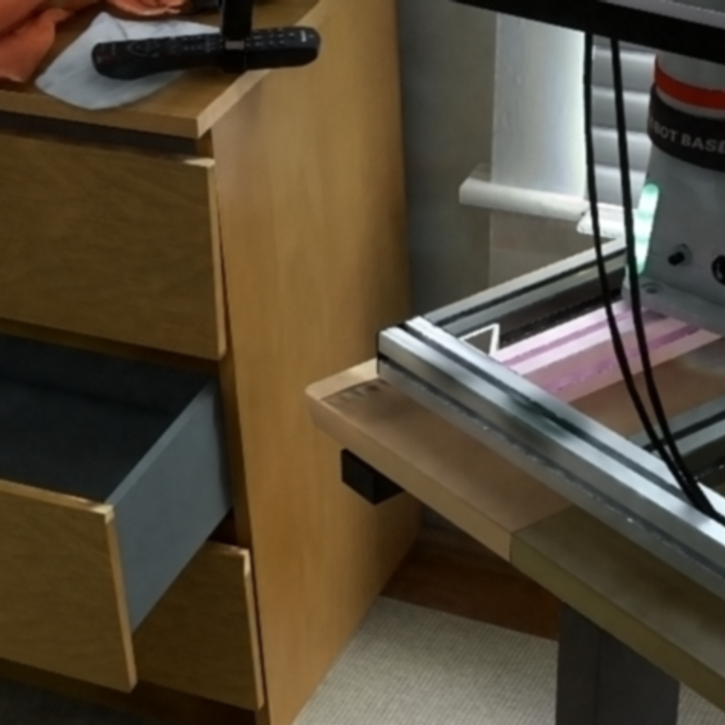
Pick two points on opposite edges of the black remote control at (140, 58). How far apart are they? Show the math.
Physical span ≈ 12.1 cm
Edges: (91, 63), (221, 52)
Span in pixels = √((221 - 91)² + (63 - 52)²) = 130 px
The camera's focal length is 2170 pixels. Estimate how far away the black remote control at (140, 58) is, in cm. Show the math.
Distance = focal length · physical span / span in pixels = 2170 · 12.1 / 130 = 202.0 cm
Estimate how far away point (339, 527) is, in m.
2.448
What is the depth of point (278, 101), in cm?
210.8
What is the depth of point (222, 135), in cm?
200.9
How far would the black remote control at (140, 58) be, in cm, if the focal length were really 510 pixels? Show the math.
Distance = focal length · physical span / span in pixels = 510 · 12.1 / 130 = 47.5 cm
